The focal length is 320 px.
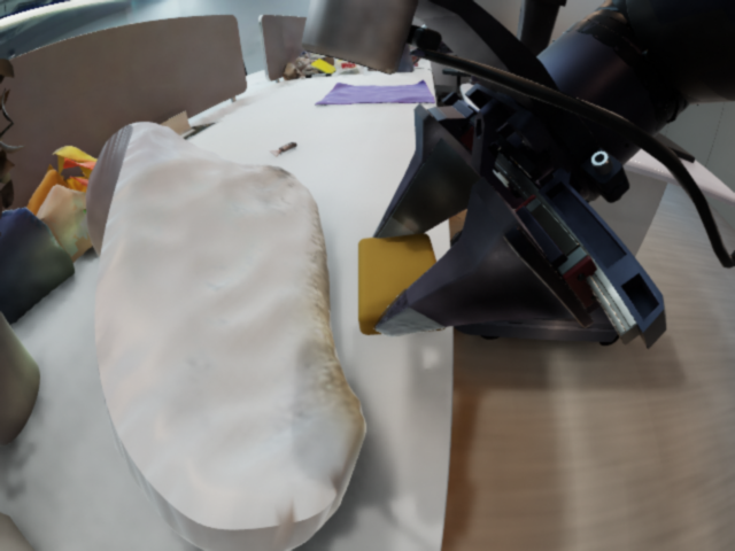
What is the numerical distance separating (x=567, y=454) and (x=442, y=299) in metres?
0.986

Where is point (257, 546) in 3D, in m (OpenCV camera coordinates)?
(-0.036, 0.090, 0.073)

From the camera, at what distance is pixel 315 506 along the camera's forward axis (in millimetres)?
84

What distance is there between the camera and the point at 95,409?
149mm

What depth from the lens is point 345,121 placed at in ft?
1.872

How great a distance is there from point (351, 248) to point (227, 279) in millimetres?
122

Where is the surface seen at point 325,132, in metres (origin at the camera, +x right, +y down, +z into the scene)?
(-0.074, -0.253, 0.517)

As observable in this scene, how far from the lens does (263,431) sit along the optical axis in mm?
108

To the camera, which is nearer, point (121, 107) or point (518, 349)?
point (121, 107)

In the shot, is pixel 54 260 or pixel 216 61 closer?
pixel 54 260

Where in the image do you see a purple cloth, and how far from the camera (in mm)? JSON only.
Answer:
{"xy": [340, 88], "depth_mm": 882}

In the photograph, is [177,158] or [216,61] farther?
[216,61]

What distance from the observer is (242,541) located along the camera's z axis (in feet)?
0.233

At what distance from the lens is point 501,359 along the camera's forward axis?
0.991m

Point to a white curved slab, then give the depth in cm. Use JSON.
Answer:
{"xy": [177, 362], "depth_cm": 11.0}

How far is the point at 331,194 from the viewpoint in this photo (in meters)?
0.335

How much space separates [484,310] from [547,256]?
0.132 feet

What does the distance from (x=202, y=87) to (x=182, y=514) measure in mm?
1062

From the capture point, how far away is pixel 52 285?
0.780ft
